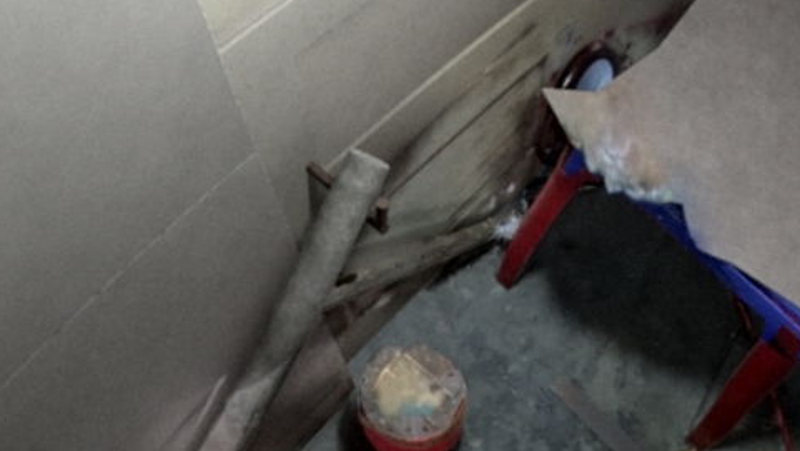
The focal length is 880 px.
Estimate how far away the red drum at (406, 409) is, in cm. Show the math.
True size ≈ 18.3 cm
Opposite edges: (356, 403), (463, 416)
Size in the image = √((463 - 356)² + (416 - 403)²) = 108 px
Depth = focal length · true size / size in the image = 880 · 18.3 / 108 = 149.1 cm
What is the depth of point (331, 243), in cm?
107.7
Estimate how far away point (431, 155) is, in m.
1.41
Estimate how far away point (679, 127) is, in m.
1.25
